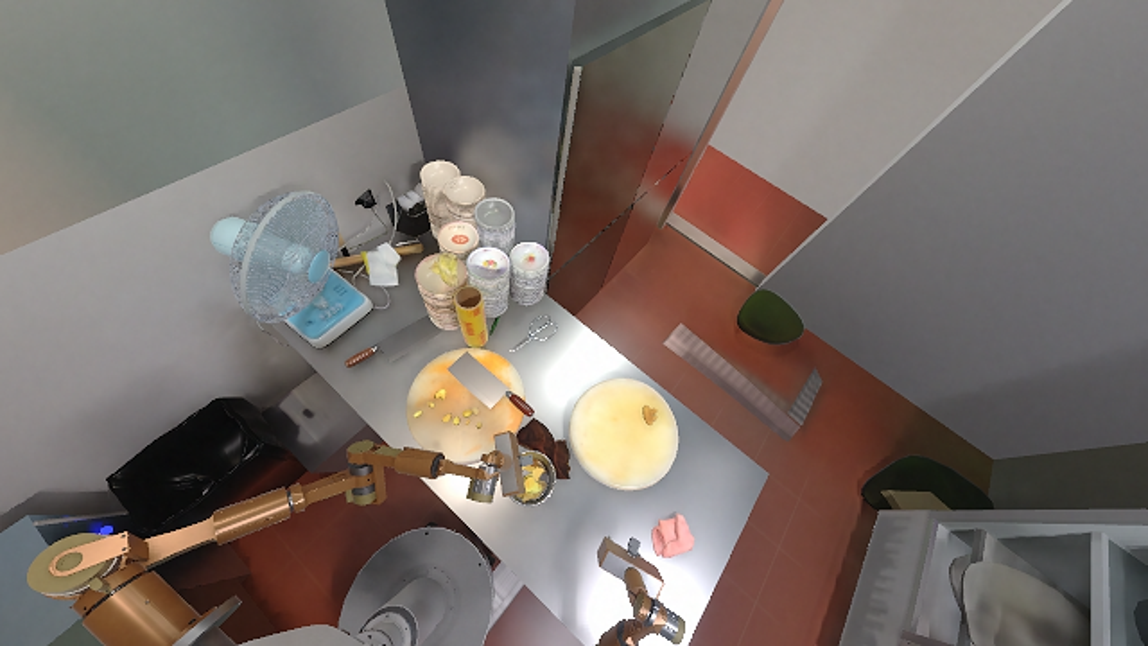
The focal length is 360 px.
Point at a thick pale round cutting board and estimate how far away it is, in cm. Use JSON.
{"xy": [596, 436], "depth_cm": 121.3}
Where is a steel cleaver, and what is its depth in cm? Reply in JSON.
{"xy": [479, 377], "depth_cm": 122.6}
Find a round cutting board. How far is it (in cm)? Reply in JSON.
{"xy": [456, 442], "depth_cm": 113.0}
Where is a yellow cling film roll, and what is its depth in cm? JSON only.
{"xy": [469, 318], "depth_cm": 113.1}
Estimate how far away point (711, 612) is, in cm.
177.7
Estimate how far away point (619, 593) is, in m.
1.078
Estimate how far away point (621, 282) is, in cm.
261.4
